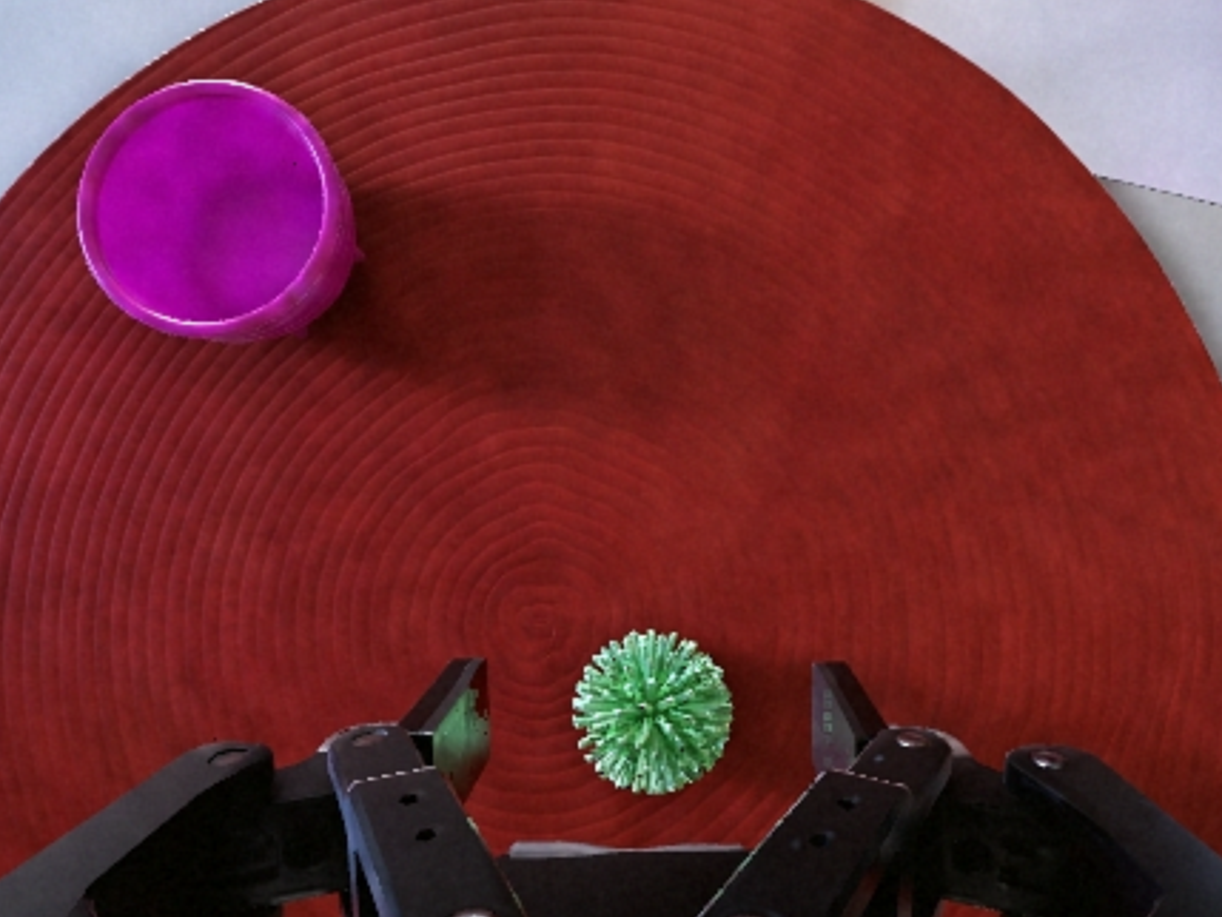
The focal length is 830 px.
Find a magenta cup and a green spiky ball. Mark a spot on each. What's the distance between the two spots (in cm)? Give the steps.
Magenta cup: pixel (169, 223), depth ≈ 21.0 cm
Green spiky ball: pixel (682, 707), depth ≈ 19.2 cm
Difference across the image ≈ 17.5 cm
Depth difference = 21.0 - 19.2 = 1.8 cm
Total distance = sqrt(difference across the image^2 + depth difference^2) = sqrt(17.5^2 + 1.8^2) = 17.6 cm
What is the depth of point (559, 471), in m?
0.22
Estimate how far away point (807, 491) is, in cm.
21.7
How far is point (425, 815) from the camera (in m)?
0.10
